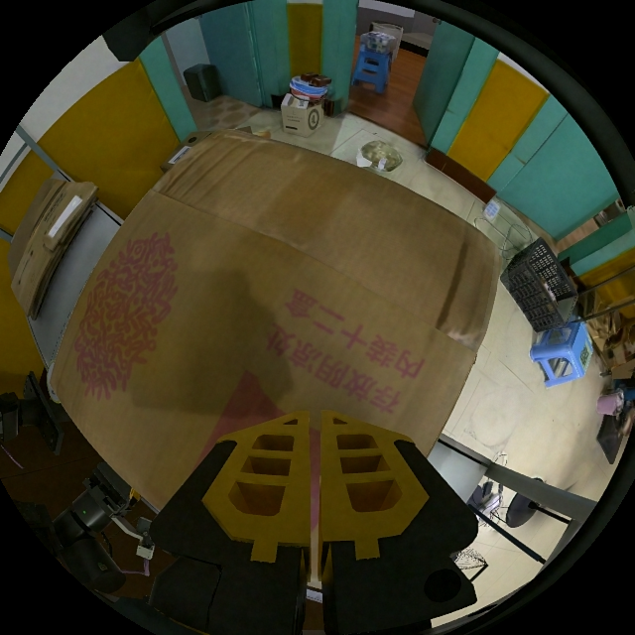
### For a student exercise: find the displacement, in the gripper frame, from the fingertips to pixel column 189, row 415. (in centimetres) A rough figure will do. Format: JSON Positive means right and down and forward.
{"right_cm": -8, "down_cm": 3, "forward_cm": 3}

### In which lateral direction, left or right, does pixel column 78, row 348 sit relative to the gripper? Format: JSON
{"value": "left"}

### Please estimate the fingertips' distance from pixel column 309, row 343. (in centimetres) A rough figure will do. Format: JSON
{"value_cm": 5}

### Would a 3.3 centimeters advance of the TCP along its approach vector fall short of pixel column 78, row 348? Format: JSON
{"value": true}

